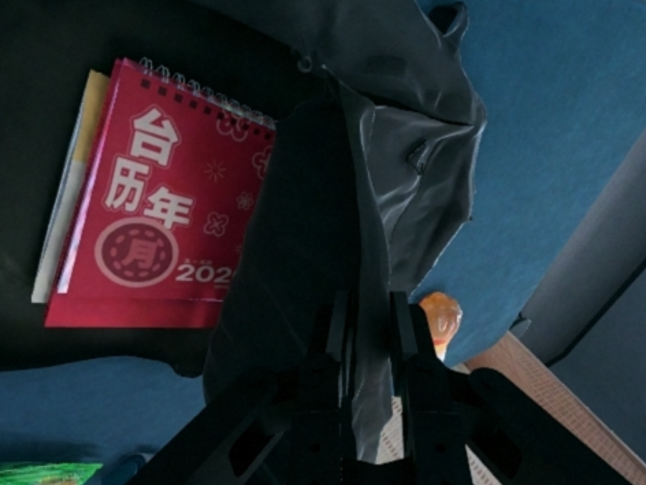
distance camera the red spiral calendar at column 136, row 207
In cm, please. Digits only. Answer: 24.3
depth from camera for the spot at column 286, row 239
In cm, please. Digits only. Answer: 19.6
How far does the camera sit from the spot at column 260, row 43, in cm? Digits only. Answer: 24.7
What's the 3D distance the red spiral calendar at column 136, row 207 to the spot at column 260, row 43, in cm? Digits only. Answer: 12.4
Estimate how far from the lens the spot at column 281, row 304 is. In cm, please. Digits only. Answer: 20.4
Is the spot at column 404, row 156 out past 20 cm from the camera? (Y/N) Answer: Y.
